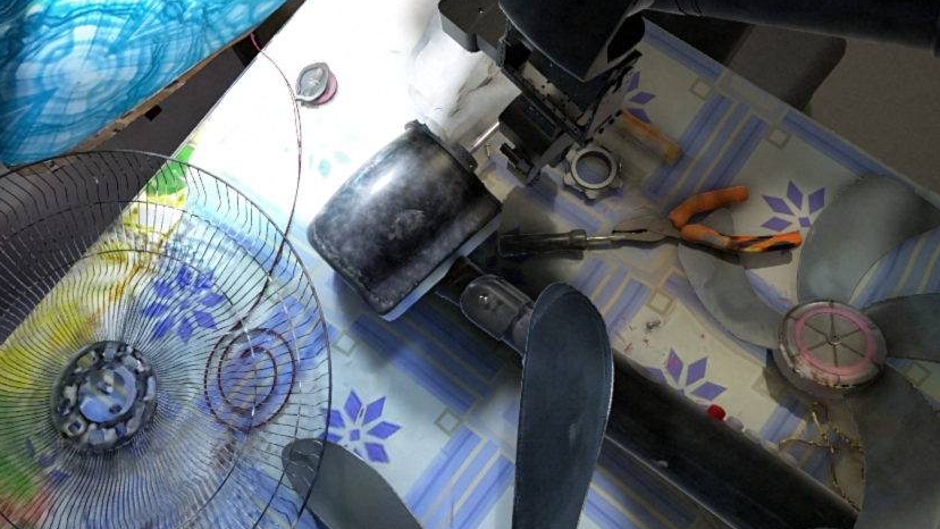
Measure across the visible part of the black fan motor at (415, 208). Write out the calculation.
Real span: about 18.1 cm
Edges: (341, 278), (472, 156)
Span in the image = sqrt((472 - 341)^2 + (278 - 156)^2) = 179 px
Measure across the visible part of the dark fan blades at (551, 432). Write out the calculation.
Real span: about 7.9 cm
Edges: (517, 427), (602, 440)
Span in the image = sqrt((602 - 517)^2 + (440 - 427)^2) = 86 px
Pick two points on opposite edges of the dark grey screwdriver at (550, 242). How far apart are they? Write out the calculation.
Real span: about 13.7 cm
Edges: (498, 246), (625, 237)
Span in the image = sqrt((625 - 498)^2 + (246 - 237)^2) = 127 px
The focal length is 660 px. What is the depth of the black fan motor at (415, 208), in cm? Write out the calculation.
Depth = focal length * real span / span in the image = 660 * 18.1 / 179 = 66.7 cm
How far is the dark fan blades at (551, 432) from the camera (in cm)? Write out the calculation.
Depth = focal length * real span / span in the image = 660 * 7.9 / 86 = 60.6 cm
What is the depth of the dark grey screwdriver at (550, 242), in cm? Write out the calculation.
Depth = focal length * real span / span in the image = 660 * 13.7 / 127 = 71.2 cm
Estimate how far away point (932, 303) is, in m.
0.64
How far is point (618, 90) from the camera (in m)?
0.48
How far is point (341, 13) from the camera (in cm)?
81.3
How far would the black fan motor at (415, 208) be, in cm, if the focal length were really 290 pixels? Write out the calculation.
Depth = focal length * real span / span in the image = 290 * 18.1 / 179 = 29.3 cm
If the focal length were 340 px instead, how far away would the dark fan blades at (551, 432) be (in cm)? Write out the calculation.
Depth = focal length * real span / span in the image = 340 * 7.9 / 86 = 31.2 cm
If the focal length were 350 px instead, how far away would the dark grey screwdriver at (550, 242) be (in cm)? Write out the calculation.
Depth = focal length * real span / span in the image = 350 * 13.7 / 127 = 37.8 cm
